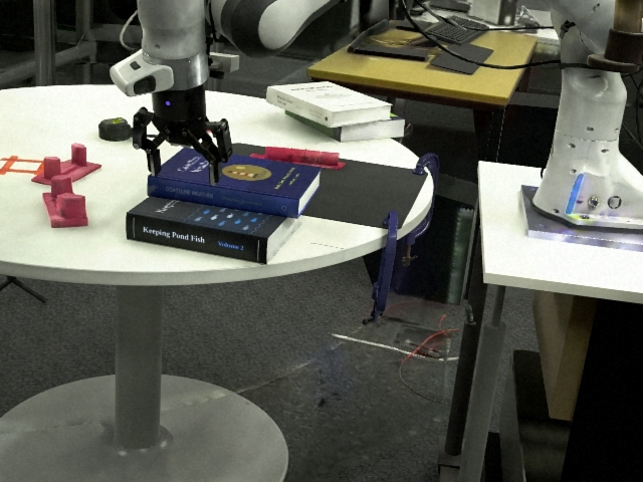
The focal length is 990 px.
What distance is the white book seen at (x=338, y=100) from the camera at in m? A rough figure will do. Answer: approximately 2.2 metres
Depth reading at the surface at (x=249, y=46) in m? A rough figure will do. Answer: approximately 1.3 metres
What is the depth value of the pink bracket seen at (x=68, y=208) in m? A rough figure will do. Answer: approximately 1.6 metres
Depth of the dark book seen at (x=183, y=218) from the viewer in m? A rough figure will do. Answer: approximately 1.6 metres
